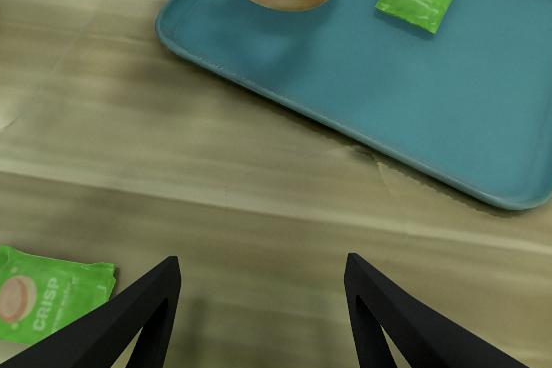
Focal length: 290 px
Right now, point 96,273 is 12 cm from the gripper tips.
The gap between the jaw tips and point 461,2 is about 28 cm.
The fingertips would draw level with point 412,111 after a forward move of 13 cm.
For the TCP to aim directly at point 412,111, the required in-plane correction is 11 cm to the right and 3 cm up.
